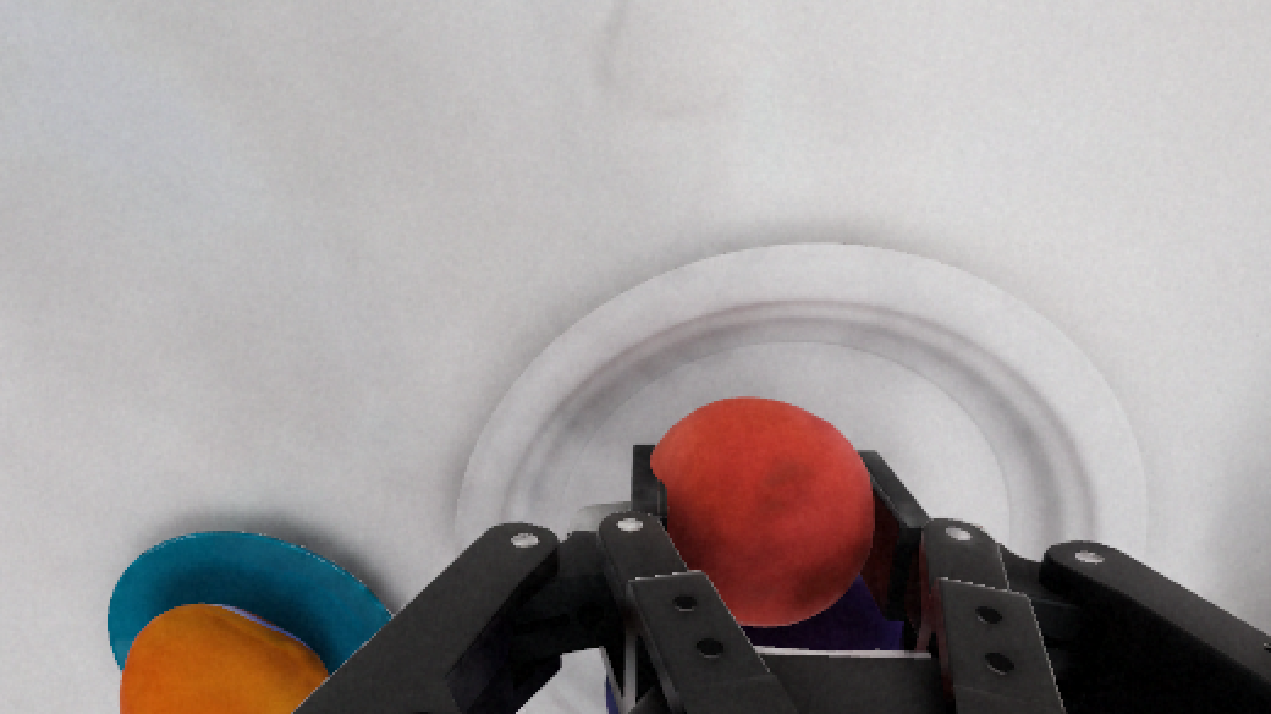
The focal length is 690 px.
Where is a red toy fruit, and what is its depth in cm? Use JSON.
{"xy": [771, 519], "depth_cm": 12.8}
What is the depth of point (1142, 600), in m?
0.10
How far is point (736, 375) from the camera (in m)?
0.18
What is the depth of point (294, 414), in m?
0.20
